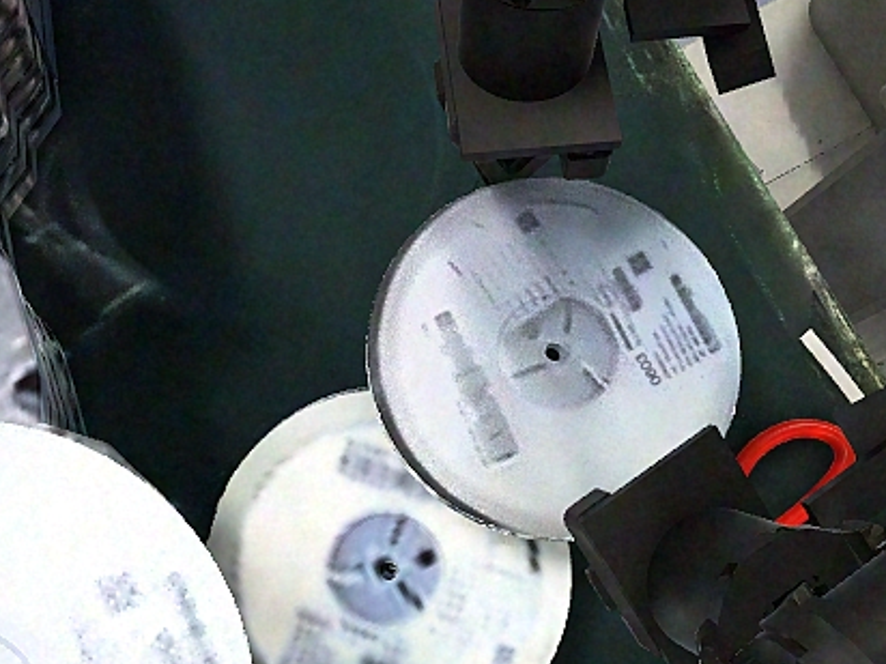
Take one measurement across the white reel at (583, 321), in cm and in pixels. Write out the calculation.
Actual size ≈ 17.8 cm
Edge pixels: (393, 450), (696, 246)
Size in pixels = √((696 − 393)² + (450 − 246)²) = 365 px
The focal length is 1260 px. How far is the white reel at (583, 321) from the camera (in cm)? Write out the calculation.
Distance from the camera = focal length × actual size / size in pixels = 1260 × 17.8 / 365 = 61.4 cm
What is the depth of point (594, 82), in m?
0.520
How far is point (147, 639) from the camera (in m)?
0.372
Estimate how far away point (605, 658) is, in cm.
64.2
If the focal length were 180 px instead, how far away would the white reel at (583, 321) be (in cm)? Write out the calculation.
Distance from the camera = focal length × actual size / size in pixels = 180 × 17.8 / 365 = 8.8 cm
